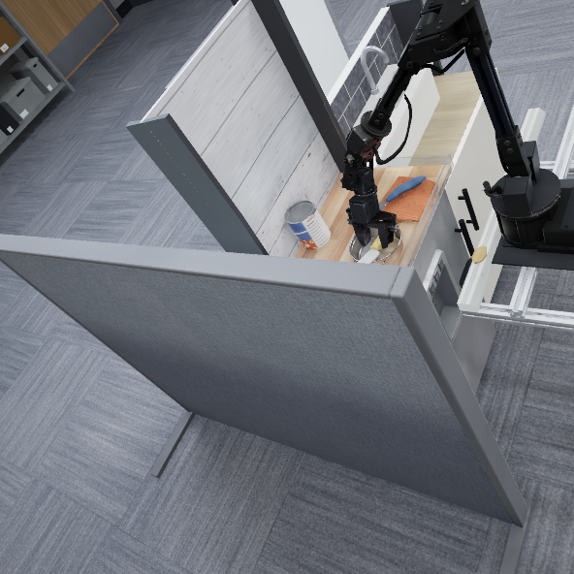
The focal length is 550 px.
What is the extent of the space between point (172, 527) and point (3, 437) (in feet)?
3.288

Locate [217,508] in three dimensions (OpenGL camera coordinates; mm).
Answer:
(-192, -614, -1534)

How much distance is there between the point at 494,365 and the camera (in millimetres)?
1422

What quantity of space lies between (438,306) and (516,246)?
1.164ft

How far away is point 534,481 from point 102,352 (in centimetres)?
163.8

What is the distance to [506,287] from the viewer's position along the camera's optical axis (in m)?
1.548

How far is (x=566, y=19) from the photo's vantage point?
7.113 ft

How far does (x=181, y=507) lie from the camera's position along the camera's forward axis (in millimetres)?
1590

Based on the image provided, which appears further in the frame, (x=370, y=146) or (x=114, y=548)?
(x=114, y=548)

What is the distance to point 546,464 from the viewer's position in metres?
1.224

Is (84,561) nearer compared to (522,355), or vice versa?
(522,355)

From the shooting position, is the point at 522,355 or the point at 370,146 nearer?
the point at 370,146

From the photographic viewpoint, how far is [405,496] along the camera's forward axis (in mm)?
1320

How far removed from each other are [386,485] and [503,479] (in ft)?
1.347

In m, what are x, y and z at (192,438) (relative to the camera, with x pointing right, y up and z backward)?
(-0.296, -0.475, -1.729)

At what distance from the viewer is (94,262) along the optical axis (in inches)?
38.50

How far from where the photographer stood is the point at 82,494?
5.893 feet
